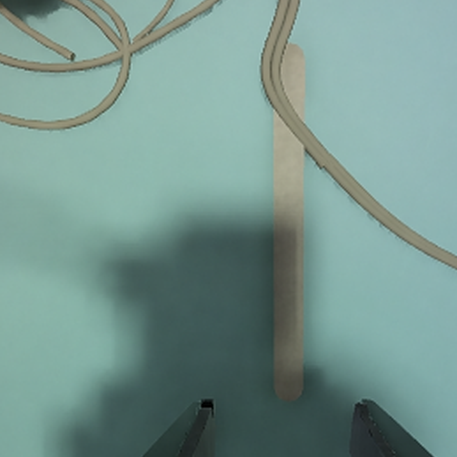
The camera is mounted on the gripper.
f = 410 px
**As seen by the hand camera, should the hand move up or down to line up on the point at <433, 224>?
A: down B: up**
B

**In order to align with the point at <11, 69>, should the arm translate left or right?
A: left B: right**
A

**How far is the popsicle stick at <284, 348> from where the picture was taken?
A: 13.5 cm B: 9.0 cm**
A

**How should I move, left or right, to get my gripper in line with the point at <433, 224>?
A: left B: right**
B

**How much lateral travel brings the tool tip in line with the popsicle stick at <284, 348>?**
Right by 0.2 cm.

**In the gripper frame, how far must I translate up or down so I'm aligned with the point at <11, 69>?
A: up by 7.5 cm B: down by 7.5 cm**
A

